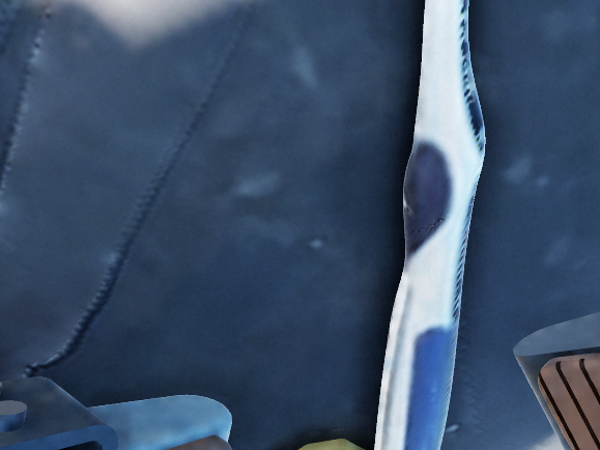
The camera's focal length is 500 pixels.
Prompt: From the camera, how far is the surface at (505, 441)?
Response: 5.4 inches.

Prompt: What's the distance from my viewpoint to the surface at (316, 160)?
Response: 3.7 inches.

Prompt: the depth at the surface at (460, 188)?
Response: 3.4 inches.

